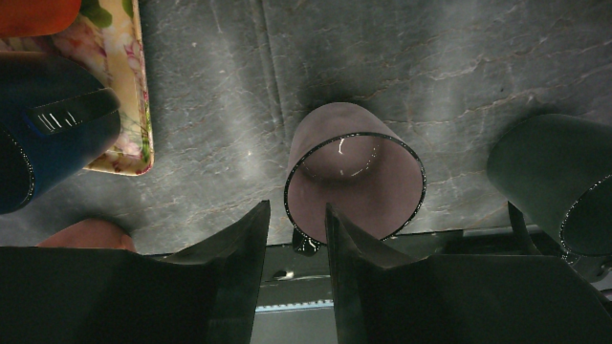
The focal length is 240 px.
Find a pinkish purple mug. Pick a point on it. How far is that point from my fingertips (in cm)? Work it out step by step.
Where the fingertips would meet: at (295, 199), depth ~ 14.2 cm
Pinkish purple mug: at (384, 194), depth ~ 19.6 cm
Ahead = object depth - fingertip depth = 19.6 - 14.2 = 5.4 cm
Right of the fingertips ~ 7.1 cm
Down from the fingertips ~ 0.2 cm
Straight-line distance = sqrt(ahead**2 + right**2 + down**2) = sqrt(5.4**2 + 7.1**2 + 0.2**2) = 8.9 cm
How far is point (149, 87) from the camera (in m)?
0.197
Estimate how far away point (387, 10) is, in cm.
17.5
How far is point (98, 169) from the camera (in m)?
0.214
